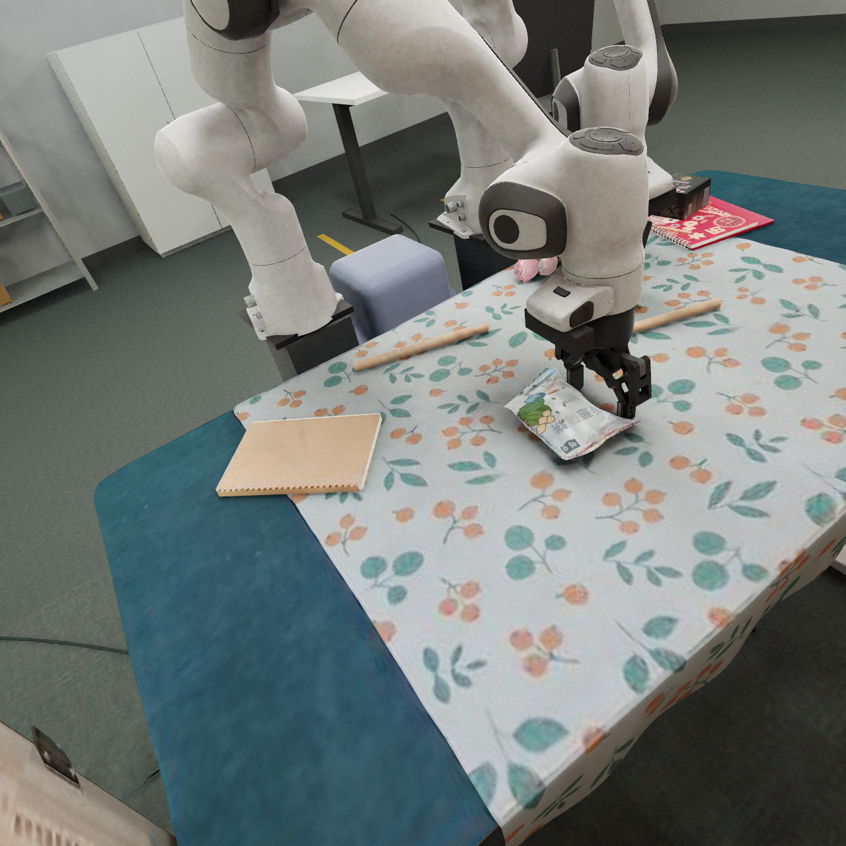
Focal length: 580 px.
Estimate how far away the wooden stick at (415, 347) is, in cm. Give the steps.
Actual size ~ 23.6 cm
Opposite edges: (352, 367), (488, 326)
Size in the image = sqrt((488 - 352)**2 + (367 - 326)**2) = 142 px
Distance from the camera = focal length * actual size / size in the image = 580 * 23.6 / 142 = 96.4 cm
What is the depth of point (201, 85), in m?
0.807
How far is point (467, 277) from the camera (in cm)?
140.3
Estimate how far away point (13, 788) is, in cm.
38.7
